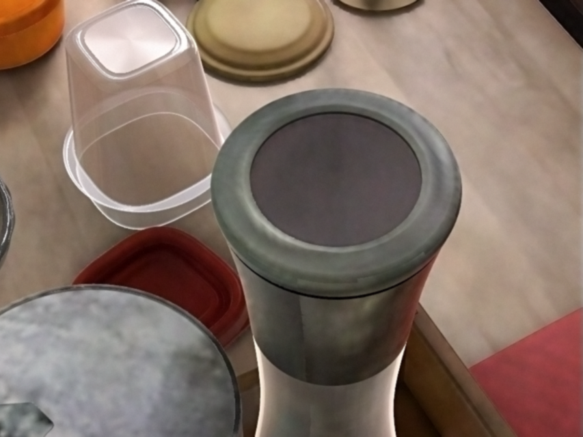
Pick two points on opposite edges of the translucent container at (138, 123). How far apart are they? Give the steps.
True size: about 9.7 cm
Edge pixels: (93, 15), (178, 218)
Size in pixels = sqrt((178 - 93)^2 + (218 - 15)^2) = 220 px
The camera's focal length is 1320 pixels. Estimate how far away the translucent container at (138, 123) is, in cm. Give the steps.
Distance from the camera = focal length * true size / size in pixels = 1320 * 9.7 / 220 = 58.2 cm
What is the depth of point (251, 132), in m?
0.344
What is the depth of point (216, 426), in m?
0.348
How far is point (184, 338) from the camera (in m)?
0.366
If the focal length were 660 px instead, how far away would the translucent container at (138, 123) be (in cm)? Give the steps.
Distance from the camera = focal length * true size / size in pixels = 660 * 9.7 / 220 = 29.1 cm
